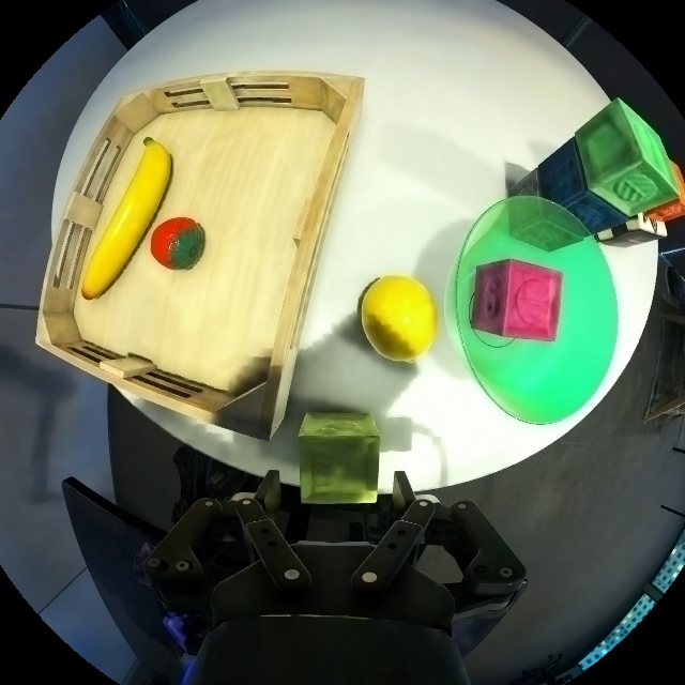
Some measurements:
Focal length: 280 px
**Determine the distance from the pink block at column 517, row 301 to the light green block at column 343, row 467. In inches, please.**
approx. 6.5 inches

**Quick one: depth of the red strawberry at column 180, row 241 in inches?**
approx. 7.1 inches

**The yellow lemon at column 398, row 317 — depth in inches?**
approx. 6.8 inches

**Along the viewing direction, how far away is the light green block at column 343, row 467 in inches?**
approx. 6.9 inches

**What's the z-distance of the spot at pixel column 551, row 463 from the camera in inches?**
approx. 39.0 inches

